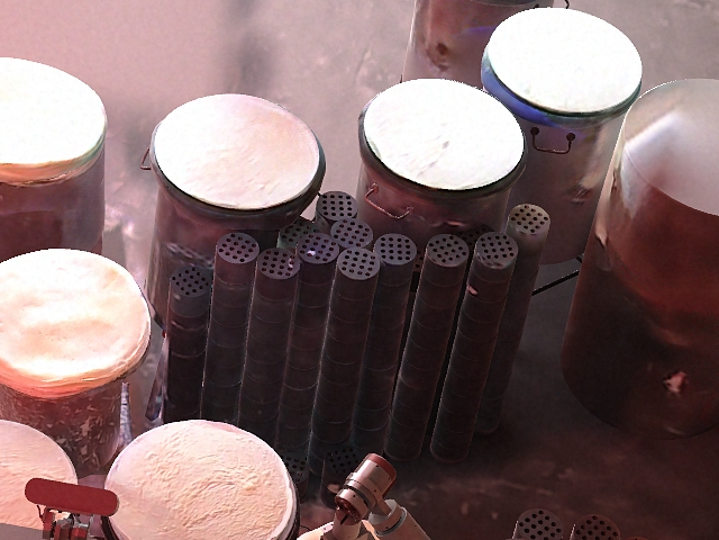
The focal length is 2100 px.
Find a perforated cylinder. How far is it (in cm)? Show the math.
Pixel: (534, 230)
Endpoints: (520, 255), (533, 204)
Apparent size = sqrt((533 - 520)^2 + (255 - 204)^2) = 53 px
Actual size ≈ 12.5 cm
Distance = focal length * actual size / apparent size = 2100 * 12.5 / 53 = 495.3 cm
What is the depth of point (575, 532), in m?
4.402
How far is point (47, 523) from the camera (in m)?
3.477
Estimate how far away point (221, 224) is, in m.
4.840
